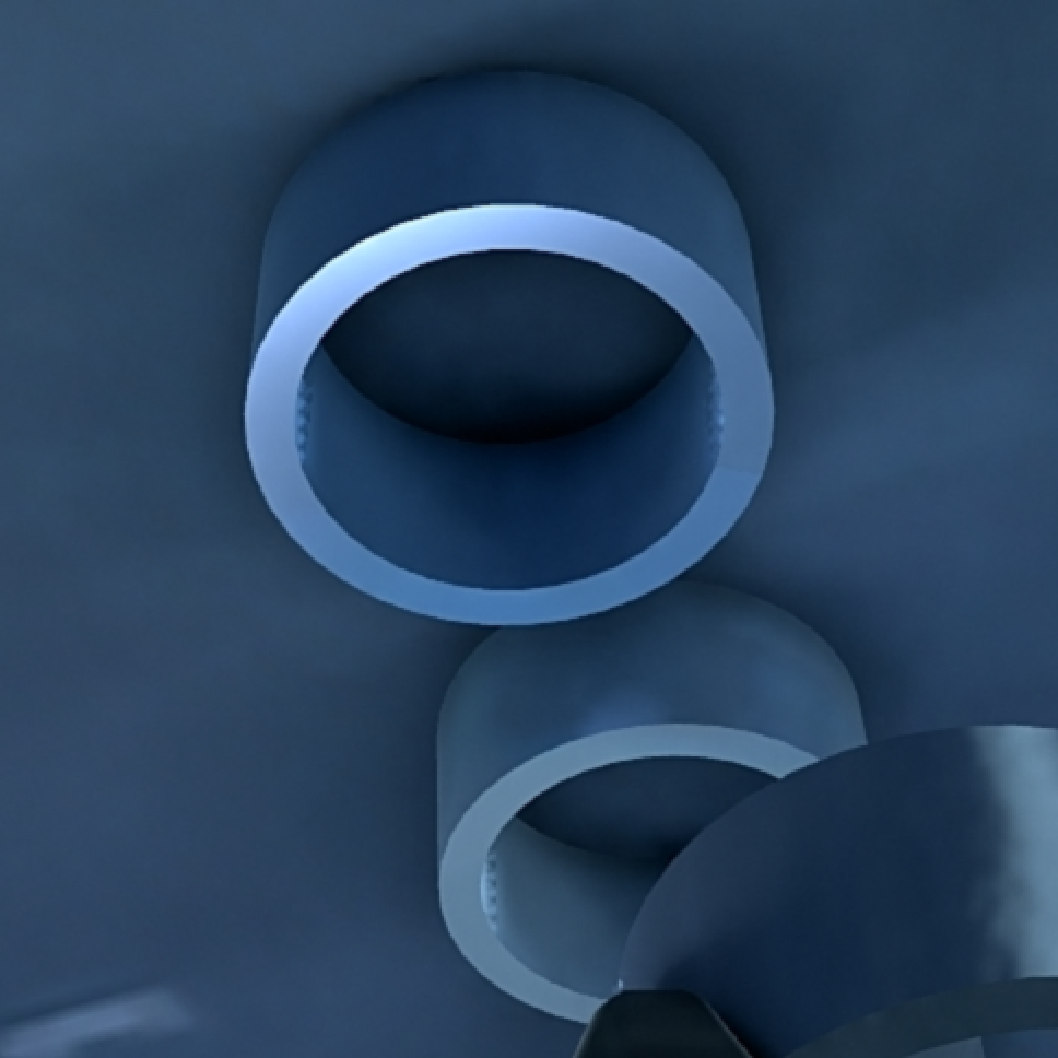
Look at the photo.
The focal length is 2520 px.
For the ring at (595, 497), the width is 2 centimetres.
